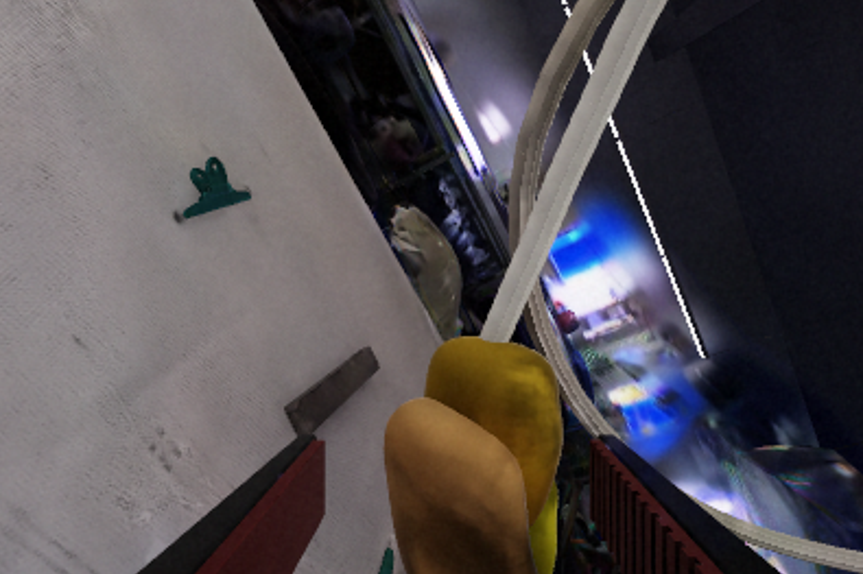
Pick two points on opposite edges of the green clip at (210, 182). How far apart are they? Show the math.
True size ≈ 5.9 cm
Opposite edges: (205, 166), (218, 209)
Size in pixels = √((218 − 205)² + (209 − 166)²) = 45 px
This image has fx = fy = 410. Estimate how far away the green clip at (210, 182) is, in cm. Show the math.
Depth = focal length × true size / size in pixels = 410 × 5.9 / 45 = 53.8 cm
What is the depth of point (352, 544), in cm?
54.6
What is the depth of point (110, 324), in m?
0.38
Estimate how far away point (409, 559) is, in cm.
12.5
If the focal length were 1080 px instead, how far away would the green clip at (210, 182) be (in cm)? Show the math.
Depth = focal length × true size / size in pixels = 1080 × 5.9 / 45 = 141.6 cm
